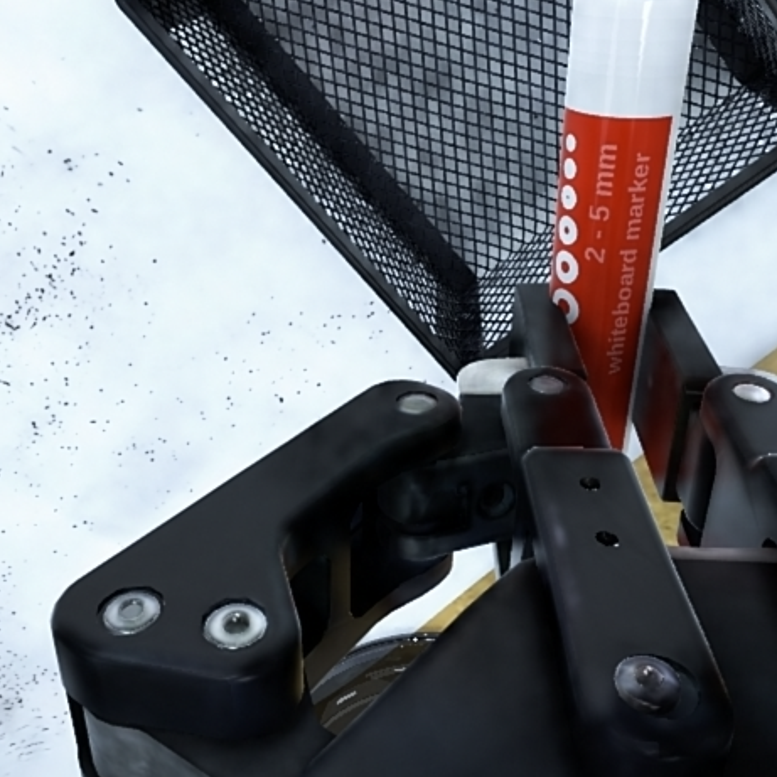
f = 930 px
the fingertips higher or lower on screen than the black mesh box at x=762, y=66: lower
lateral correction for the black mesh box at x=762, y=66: right
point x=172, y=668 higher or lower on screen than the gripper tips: lower
